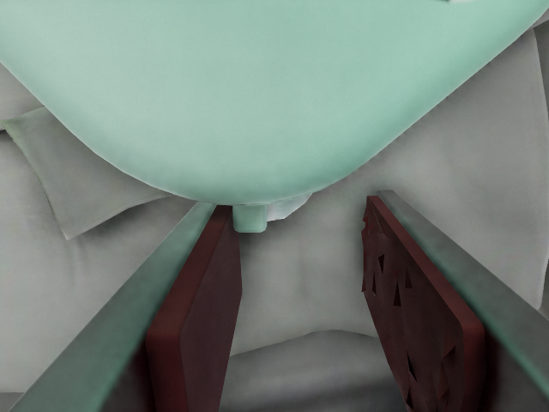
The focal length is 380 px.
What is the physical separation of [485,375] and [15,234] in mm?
93

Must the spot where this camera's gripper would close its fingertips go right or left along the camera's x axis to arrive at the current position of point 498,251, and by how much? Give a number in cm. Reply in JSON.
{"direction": "right", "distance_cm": 4.5}

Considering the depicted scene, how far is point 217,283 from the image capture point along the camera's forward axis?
53mm

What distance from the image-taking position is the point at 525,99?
0.074 meters

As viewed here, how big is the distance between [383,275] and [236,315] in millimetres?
28

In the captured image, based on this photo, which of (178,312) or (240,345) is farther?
(240,345)

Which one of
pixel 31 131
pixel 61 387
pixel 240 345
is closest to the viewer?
pixel 61 387

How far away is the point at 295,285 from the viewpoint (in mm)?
90

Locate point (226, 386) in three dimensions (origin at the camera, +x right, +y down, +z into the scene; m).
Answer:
(-0.011, 0.042, 0.088)

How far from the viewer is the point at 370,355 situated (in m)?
0.087

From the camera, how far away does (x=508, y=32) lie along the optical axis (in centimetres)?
4.3

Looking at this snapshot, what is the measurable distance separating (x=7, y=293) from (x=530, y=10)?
4.27 inches

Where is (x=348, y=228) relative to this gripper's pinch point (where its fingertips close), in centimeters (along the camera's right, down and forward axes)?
(1.1, -0.3, 0.4)

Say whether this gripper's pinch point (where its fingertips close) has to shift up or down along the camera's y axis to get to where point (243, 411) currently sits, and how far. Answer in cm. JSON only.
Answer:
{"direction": "down", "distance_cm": 3.8}

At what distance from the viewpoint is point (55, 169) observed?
0.235 ft

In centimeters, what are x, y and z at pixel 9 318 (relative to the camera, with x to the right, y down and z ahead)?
(-6.0, 2.6, 8.8)

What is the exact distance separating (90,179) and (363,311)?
0.064 meters

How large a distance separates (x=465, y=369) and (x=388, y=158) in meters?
0.051

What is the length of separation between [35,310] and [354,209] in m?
0.075

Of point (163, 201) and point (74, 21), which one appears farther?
point (163, 201)

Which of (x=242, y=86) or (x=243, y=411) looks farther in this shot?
(x=243, y=411)

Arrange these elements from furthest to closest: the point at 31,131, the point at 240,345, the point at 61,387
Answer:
the point at 240,345 > the point at 31,131 > the point at 61,387

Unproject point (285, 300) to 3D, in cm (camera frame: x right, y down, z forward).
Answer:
(0.3, 2.3, 9.0)

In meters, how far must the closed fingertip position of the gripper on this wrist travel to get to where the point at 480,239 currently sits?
0.040

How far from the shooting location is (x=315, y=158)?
4.4 cm

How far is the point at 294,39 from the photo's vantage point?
1.59 inches

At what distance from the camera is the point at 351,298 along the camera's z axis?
0.087 meters
